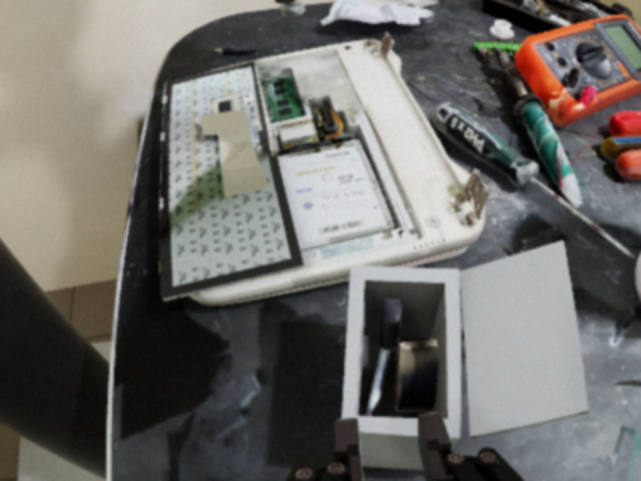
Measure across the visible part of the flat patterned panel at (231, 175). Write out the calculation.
True span ≈ 9.4 cm
Edges: (160, 192), (278, 164)
Apparent span = √((278 - 160)² + (192 - 164)²) = 121 px
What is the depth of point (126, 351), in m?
0.300
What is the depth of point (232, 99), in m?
0.423
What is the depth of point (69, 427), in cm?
38.7
